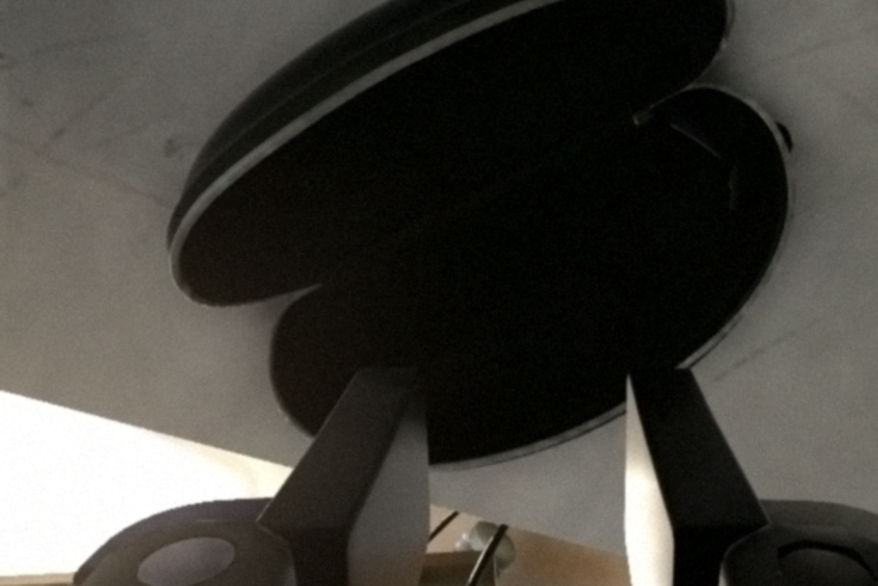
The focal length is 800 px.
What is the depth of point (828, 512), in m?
0.06
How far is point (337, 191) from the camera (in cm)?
23.4
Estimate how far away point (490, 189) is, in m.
0.23
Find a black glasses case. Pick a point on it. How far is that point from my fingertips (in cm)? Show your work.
Where the fingertips would meet: at (524, 456), depth ≈ 9.2 cm
Black glasses case: at (423, 183), depth ≈ 23.2 cm
Forward = object depth − fingertip depth = 23.2 − 9.2 = 14.0 cm
Right of the fingertips ≈ -3.2 cm
Down from the fingertips ≈ -4.6 cm
Straight-line distance = √(forward² + right² + down²) = √(14.0² + (-3.2)² + (-4.6)²) = 15.1 cm
